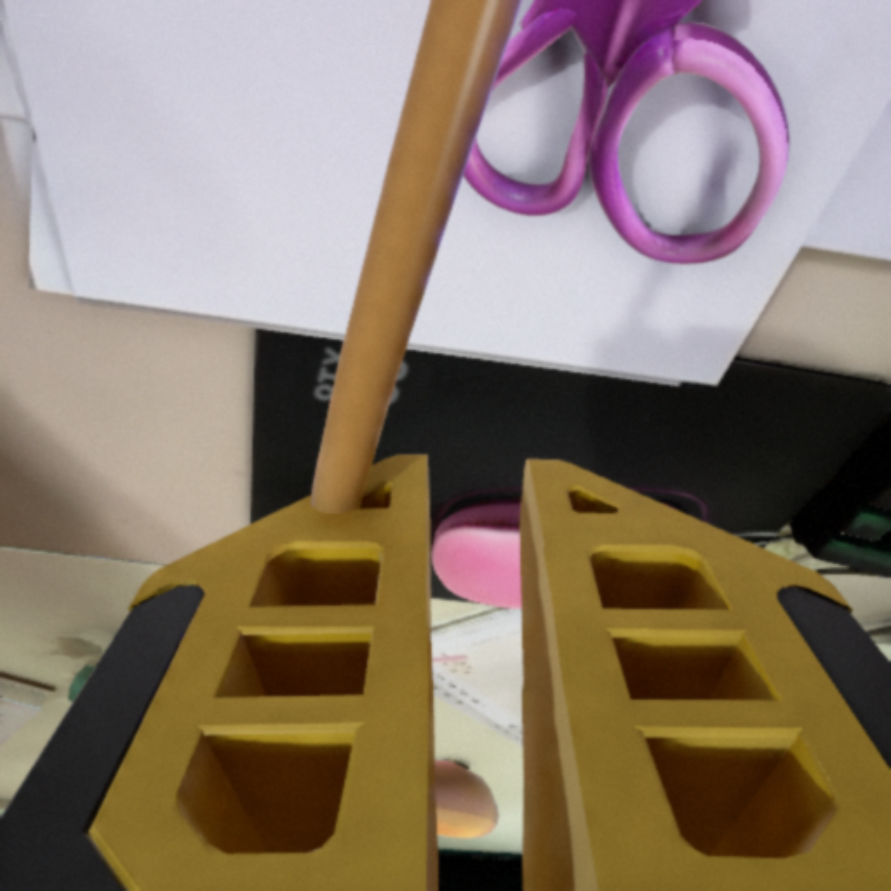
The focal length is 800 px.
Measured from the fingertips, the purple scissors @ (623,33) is 10.9 cm away.
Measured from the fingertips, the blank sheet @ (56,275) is 20.0 cm away.
